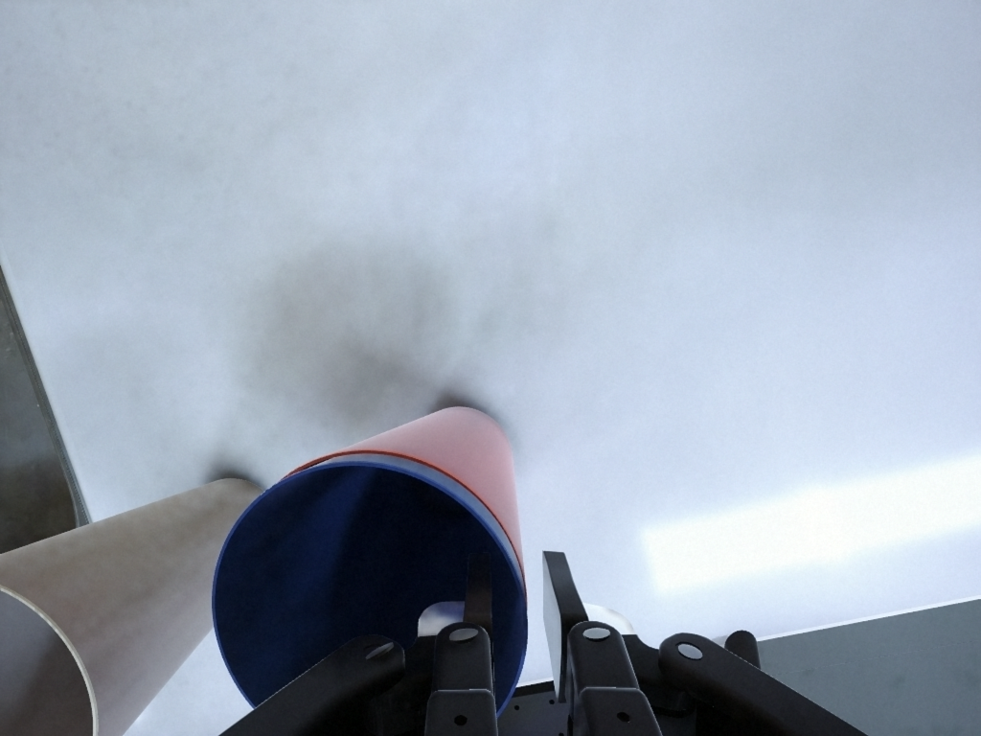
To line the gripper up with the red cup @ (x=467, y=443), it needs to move 1.8cm to the left.
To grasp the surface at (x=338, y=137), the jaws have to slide left.
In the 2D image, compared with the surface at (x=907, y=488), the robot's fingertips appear lower.
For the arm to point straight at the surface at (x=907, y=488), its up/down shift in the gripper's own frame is 1.1cm down.
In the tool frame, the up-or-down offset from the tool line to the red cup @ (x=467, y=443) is 3.4cm up.
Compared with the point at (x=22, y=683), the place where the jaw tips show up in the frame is higher.
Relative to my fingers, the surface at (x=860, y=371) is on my right.
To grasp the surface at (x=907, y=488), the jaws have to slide right.
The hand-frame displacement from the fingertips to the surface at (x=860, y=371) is 18.6cm to the right, 5.2cm up and 12.5cm forward.
